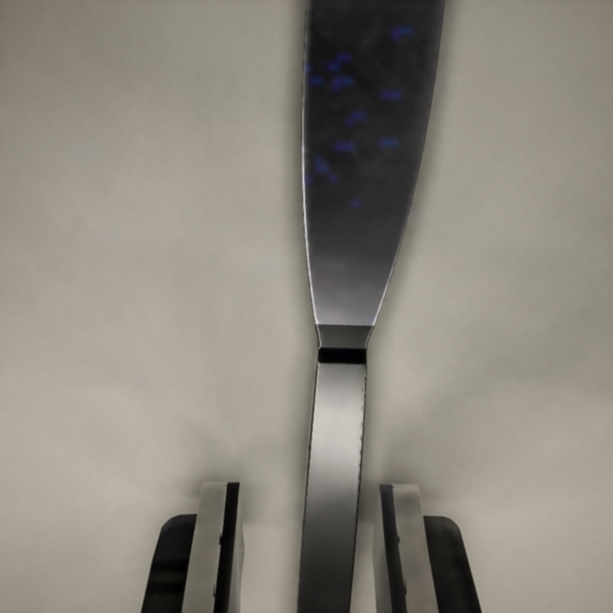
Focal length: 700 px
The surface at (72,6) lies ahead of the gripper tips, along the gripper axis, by 0.2 inches.
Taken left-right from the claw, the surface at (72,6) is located 1.2 inches to the left.
